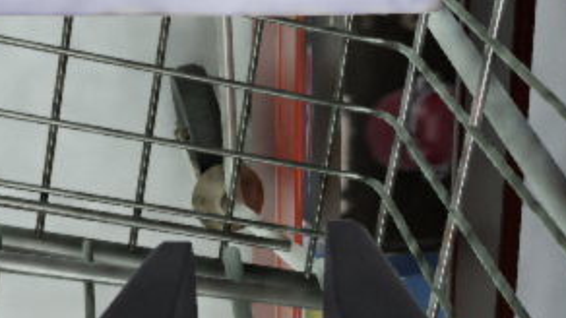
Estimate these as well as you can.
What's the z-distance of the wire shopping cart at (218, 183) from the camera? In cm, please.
The depth is 69.7 cm.

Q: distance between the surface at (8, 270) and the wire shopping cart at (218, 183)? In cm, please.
Roughly 41.6 cm in a straight line.

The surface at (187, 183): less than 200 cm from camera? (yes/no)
yes

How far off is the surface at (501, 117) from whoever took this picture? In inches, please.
Around 11.0 in.

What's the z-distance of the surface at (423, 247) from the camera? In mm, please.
I'd say 649 mm.

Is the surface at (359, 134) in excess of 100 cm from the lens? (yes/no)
no

